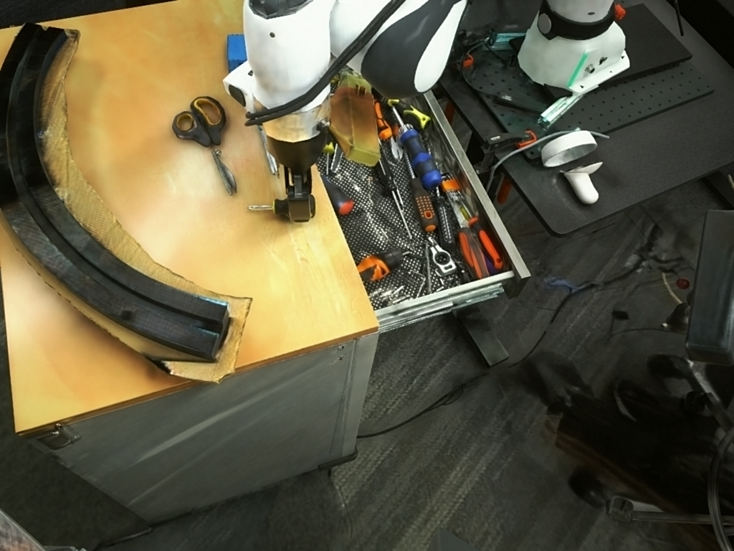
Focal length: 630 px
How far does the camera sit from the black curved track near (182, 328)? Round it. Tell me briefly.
Looks like 0.73 m.
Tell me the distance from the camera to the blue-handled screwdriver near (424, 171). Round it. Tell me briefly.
Roughly 1.08 m.
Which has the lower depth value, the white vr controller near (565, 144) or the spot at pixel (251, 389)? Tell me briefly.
The spot at pixel (251, 389) is the nearer one.
